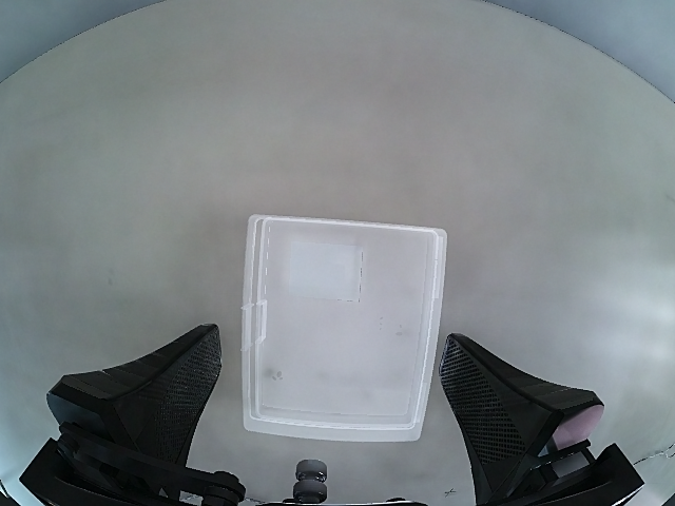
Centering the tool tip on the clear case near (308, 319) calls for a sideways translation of 1.0 centimeters left.
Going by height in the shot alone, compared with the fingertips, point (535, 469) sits lower.
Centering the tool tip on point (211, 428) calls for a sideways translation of 7.8 centimeters left.
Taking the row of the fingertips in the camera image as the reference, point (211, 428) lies below it.
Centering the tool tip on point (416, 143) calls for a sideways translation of 4.7 centimeters right.
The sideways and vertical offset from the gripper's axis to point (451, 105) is 7.3 centimeters right and 11.3 centimeters up.
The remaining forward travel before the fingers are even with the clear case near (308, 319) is 1.2 centimeters.
